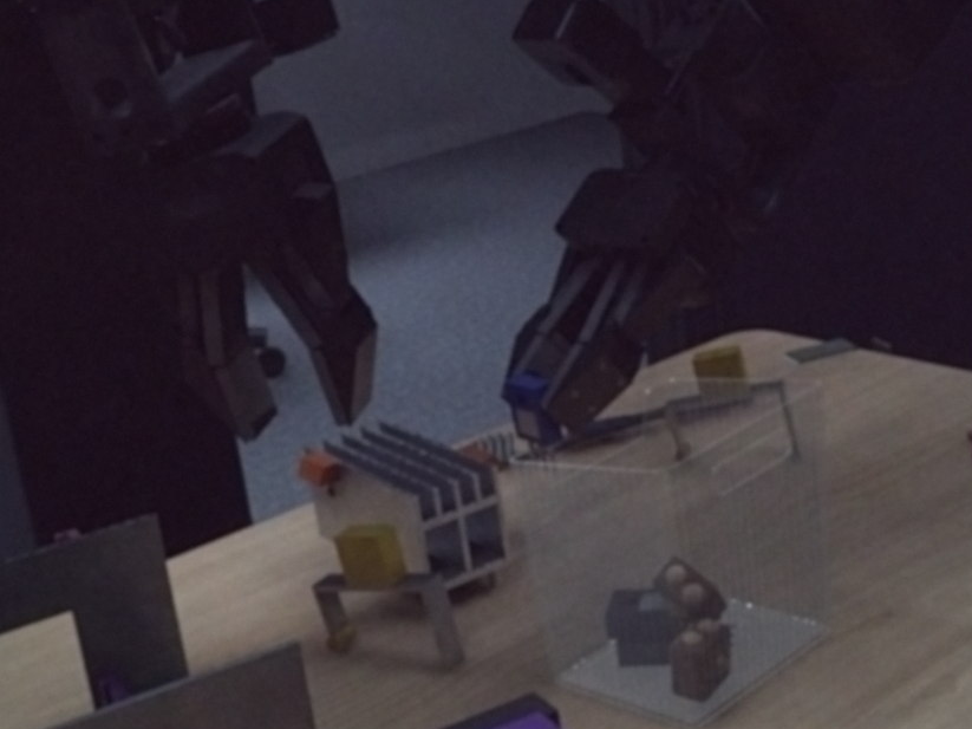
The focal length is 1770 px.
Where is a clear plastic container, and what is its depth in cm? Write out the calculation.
Position in the image: (726, 476)
Edges: (529, 559), (828, 548)
Size in pixels = √((828 − 529)² + (559 − 548)²) = 299 px
Actual size ≈ 12.9 cm
Distance = focal length × actual size / size in pixels = 1770 × 12.9 / 299 = 76.4 cm
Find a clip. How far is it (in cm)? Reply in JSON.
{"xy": [382, 553], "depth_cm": 78.7}
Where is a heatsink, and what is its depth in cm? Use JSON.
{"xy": [434, 487], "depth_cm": 83.0}
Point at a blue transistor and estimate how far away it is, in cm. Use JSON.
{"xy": [537, 422], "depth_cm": 87.9}
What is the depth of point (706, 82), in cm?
93.9
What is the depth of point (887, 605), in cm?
79.1
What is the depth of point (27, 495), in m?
1.096
